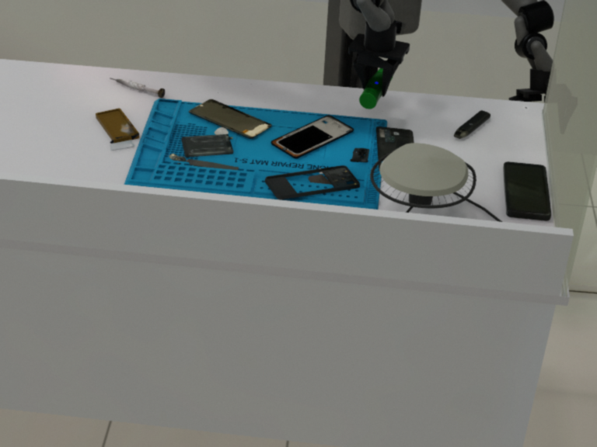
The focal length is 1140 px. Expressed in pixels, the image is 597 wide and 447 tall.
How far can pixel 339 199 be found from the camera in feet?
6.485

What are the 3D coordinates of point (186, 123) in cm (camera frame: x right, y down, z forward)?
(-21.4, -19.2, 216.9)

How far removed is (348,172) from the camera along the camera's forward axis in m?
2.045

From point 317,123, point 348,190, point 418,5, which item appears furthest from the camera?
point 418,5

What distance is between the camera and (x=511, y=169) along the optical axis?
2.068m

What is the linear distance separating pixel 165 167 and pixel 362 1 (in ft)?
1.508

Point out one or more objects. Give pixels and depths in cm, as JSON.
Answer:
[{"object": "brownish-gold container", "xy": [113, 124], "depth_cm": 214.8}, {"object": "grey phone battery", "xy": [207, 147], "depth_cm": 209.4}, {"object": "round grey disc", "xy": [413, 178], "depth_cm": 186.5}, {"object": "black phone", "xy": [522, 199], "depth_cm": 199.4}, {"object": "grey phone screen", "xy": [242, 120], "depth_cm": 217.8}]

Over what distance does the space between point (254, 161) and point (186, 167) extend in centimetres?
12.6

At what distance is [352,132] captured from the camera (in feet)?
7.115

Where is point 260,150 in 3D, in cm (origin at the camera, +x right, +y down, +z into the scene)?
(-7.0, -13.4, 210.3)

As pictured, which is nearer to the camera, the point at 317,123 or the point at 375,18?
the point at 375,18

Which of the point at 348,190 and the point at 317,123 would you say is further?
the point at 317,123

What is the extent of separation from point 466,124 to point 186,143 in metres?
0.540

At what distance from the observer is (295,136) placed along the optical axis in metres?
2.141

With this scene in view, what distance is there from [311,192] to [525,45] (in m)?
0.744

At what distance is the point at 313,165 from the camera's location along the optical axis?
206.9 cm

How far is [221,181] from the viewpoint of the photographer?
2.007 metres

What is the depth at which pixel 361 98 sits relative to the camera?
2.130m
